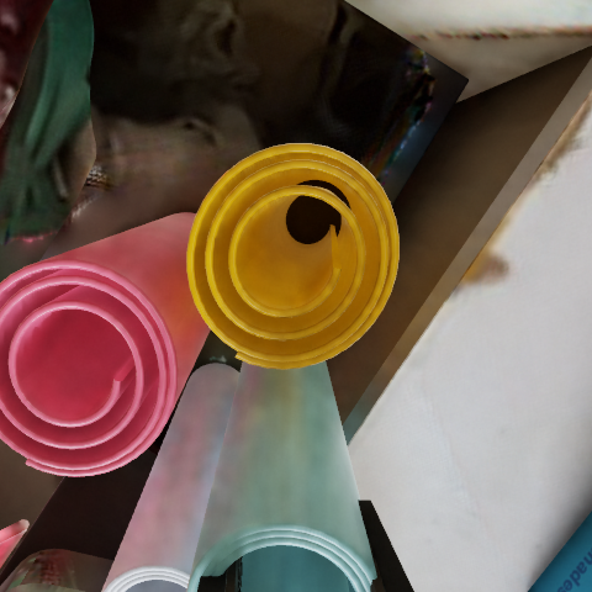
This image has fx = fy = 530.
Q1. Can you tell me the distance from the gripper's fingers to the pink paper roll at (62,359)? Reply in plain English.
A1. The pink paper roll at (62,359) is located 9.4cm from the end effector's fingertips.

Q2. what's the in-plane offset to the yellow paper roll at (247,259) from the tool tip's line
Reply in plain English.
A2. Along its own axes, the gripper should go toward the yellow paper roll at (247,259) by 1.3cm left and 7.5cm up.

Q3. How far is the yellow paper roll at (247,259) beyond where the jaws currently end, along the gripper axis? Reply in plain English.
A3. Only counting the approach direction, the yellow paper roll at (247,259) is forward of the fingertip plane by 3.6cm.

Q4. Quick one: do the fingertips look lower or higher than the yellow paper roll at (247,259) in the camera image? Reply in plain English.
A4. The fingertips are lower in the camera image.

